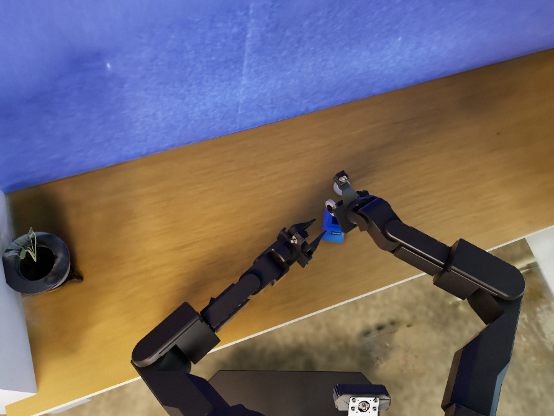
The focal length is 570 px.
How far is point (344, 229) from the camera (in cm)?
135.2
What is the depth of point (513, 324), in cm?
118.0
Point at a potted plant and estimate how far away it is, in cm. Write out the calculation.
Pixel: (36, 269)
Endpoints: (16, 238), (54, 287)
Span in pixels = sqrt((54 - 16)**2 + (287 - 238)**2) = 62 px
Real span ~ 14.7 cm
Distance from the camera = focal length * real span / span in pixels = 570 * 14.7 / 62 = 135.1 cm
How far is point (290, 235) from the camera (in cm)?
143.6
